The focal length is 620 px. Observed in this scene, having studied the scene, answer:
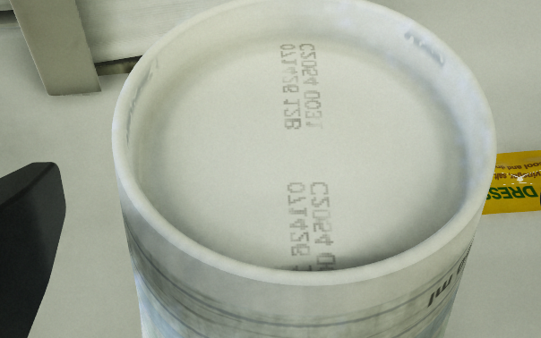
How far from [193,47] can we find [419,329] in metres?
0.063

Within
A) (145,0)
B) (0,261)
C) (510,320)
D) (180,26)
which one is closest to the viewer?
(0,261)

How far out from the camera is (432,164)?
0.335 feet

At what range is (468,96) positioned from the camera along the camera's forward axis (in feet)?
0.334

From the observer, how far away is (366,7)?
0.112 m

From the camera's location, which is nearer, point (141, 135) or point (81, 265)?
point (141, 135)

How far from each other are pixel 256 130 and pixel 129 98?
2.2cm

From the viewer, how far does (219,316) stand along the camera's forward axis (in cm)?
9.1

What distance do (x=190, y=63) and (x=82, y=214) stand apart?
0.142 meters

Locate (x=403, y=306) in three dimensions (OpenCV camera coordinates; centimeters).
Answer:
(1.9, 2.0, 9.1)

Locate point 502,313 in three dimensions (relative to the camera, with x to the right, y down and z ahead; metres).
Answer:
(0.081, 0.050, 0.216)

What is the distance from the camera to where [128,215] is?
0.307ft

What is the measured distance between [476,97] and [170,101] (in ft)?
0.171

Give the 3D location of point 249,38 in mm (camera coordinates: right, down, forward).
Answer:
(-4, -25, 120)

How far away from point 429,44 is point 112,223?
0.163 metres

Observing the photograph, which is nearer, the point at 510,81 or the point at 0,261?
the point at 0,261

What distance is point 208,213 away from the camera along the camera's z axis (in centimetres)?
9.6

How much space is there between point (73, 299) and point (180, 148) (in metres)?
0.137

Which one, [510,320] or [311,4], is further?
[510,320]

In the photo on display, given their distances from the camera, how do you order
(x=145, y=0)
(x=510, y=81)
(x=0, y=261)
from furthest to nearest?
(x=510, y=81) > (x=145, y=0) > (x=0, y=261)

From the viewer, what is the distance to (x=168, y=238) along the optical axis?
8.4cm

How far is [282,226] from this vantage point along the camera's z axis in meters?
0.095

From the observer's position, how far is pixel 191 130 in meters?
0.106
